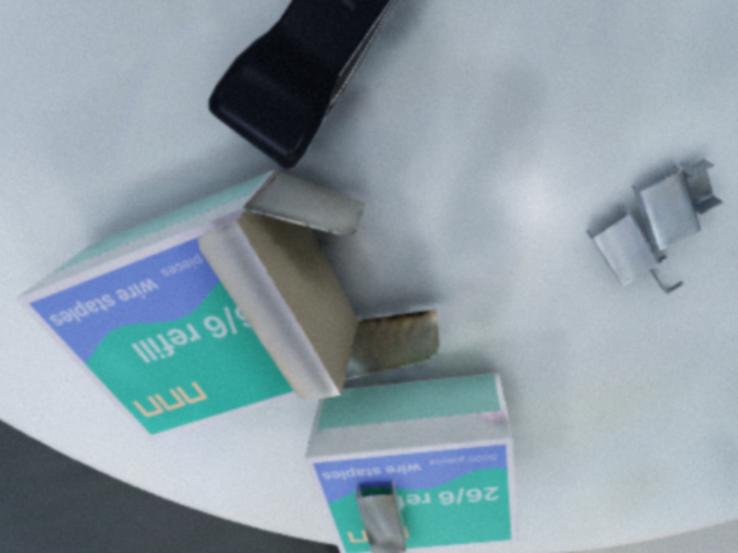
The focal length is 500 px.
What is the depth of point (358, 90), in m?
0.130
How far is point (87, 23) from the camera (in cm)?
12.2
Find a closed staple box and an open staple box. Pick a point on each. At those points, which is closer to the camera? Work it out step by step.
Closed staple box: at (470, 448), depth ≈ 15.5 cm
Open staple box: at (201, 303), depth ≈ 12.6 cm
Compare the depths: 12.6 < 15.5
Closer: open staple box
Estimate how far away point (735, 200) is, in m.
0.146
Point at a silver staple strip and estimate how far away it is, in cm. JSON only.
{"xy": [630, 263], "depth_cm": 15.0}
